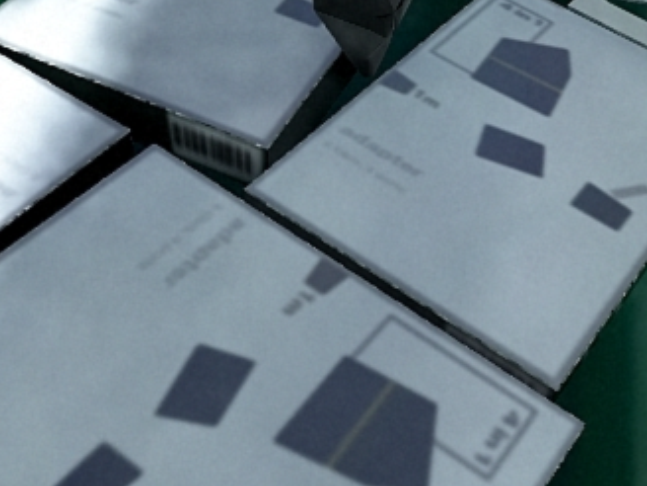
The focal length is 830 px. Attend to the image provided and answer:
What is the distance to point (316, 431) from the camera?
6.95 inches

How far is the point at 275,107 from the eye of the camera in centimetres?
24.1

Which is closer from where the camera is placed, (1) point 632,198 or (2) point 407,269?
(2) point 407,269

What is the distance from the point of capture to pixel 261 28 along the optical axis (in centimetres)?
26.3

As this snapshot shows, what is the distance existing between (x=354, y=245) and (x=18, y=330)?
0.261ft

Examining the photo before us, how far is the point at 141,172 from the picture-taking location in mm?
222

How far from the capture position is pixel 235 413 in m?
0.178

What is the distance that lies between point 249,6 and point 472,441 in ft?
0.517

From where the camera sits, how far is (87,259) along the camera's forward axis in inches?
8.00

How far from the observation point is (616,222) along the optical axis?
22.0cm

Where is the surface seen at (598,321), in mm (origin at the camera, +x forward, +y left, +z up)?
(199, -67, -19)

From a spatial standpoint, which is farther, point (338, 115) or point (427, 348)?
point (338, 115)

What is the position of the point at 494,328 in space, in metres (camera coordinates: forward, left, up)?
(0.196, -0.041, -0.020)

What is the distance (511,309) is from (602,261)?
0.101 feet

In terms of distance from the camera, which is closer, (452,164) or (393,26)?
(393,26)

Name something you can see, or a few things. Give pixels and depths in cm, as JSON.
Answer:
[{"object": "white box", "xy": [287, 463], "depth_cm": 17.2}]

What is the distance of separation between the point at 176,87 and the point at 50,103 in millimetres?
33

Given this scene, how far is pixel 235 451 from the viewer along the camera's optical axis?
173 millimetres
